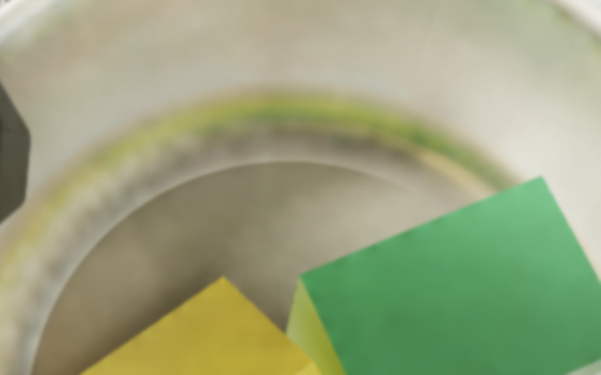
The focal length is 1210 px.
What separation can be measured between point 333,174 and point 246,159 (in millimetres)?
15

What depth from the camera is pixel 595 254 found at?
202mm

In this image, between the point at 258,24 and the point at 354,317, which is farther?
the point at 258,24

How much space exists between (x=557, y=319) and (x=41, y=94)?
81 mm

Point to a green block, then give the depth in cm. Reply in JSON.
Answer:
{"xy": [518, 340], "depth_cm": 16.3}

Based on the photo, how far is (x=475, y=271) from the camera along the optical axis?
166 millimetres

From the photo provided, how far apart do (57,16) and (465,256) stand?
0.213 feet

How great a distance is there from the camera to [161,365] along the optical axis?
6.61 inches

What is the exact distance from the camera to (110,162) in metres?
0.21

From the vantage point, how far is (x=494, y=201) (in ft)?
0.56

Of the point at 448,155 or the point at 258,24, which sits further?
the point at 448,155

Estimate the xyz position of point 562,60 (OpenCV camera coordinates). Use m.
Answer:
(0.038, -0.018, 0.178)

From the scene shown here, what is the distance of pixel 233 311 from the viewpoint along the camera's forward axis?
172 mm

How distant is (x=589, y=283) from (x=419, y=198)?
5.1 cm

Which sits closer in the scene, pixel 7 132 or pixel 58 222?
pixel 7 132

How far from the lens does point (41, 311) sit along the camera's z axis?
0.20 meters

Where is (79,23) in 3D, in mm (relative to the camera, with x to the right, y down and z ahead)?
(-31, -23, 172)

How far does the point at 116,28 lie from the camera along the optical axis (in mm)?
179
